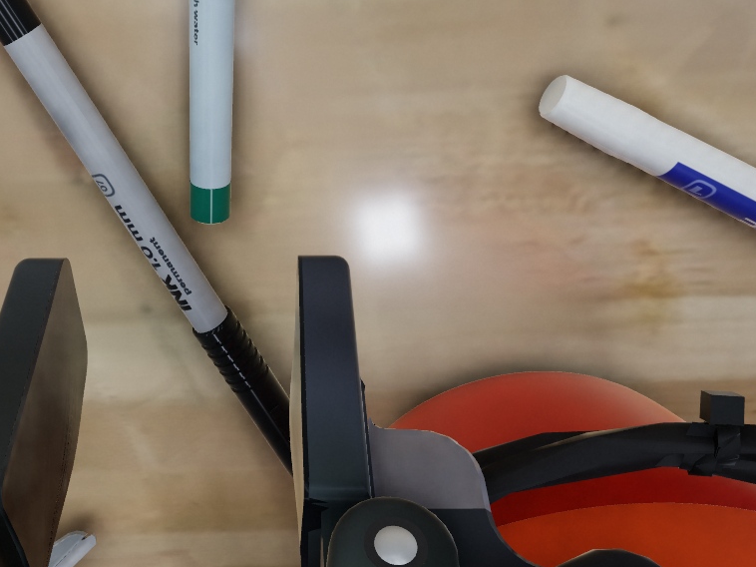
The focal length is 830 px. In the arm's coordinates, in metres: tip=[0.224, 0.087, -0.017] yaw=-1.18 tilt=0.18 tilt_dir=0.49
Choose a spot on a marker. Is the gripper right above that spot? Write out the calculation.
Marker: at (208, 204)
Spot straight below the gripper: (218, 131)
Offset right in the picture: about -0.003 m
Offset up in the picture: about -0.017 m
Picture right, in the arm's axes = (cos(yaw), sin(yaw)) = (cos(-1.18), sin(-1.18)) = (0.381, -0.925)
Picture up, in the arm's axes = (-sin(yaw), cos(yaw)) = (0.925, 0.381)
Move = offset right * picture right + offset up * picture up = -0.003 * (0.381, -0.925) + (-0.017) * (0.925, 0.381) = (-0.017, -0.004) m
New position = tip + move = (0.224, 0.087) + (-0.017, -0.004) = (0.207, 0.083) m
Length of the move = sqrt((-0.017)^2 + (-0.004)^2) = 0.017 m
Lined up (within 0.02 m)? 0.017 < 0.02, so yes
